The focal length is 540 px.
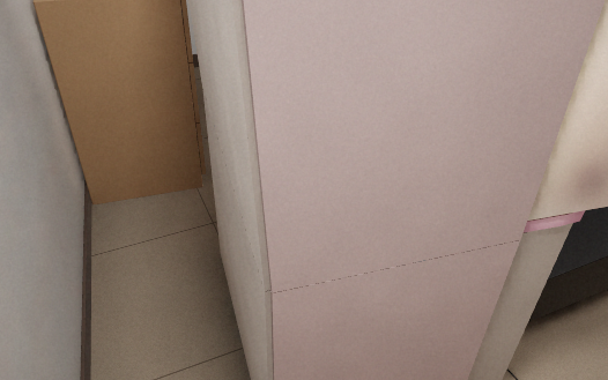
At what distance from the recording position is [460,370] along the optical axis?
4.692 feet

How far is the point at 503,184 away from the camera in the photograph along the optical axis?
3.319ft

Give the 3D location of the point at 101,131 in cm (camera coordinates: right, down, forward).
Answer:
(-76.6, -22.3, 205.2)

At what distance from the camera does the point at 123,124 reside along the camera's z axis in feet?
6.759

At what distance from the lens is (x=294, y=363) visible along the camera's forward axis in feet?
3.881

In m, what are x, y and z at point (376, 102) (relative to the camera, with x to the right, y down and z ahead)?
(0.108, -0.131, 0.810)

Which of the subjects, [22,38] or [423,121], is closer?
[423,121]

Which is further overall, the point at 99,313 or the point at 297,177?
the point at 99,313

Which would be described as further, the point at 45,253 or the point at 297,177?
the point at 45,253

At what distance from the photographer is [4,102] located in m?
1.253

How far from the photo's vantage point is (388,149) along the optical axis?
0.876 meters

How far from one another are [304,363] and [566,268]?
38.19 inches

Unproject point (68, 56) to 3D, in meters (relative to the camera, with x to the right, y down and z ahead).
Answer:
(-0.799, -0.456, 1.845)

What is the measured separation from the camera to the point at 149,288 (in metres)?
1.916

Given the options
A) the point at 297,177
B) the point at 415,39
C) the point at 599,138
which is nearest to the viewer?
the point at 415,39

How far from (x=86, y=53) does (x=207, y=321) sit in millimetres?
1000

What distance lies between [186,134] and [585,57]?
5.196 ft

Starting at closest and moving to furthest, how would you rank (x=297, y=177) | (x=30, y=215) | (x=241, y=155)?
(x=297, y=177) → (x=241, y=155) → (x=30, y=215)

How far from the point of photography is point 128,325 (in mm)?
1794

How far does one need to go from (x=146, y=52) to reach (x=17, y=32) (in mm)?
475

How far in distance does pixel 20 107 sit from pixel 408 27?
108.4cm

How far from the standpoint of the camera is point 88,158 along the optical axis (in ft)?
6.920

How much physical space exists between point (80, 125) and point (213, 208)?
23.66 inches
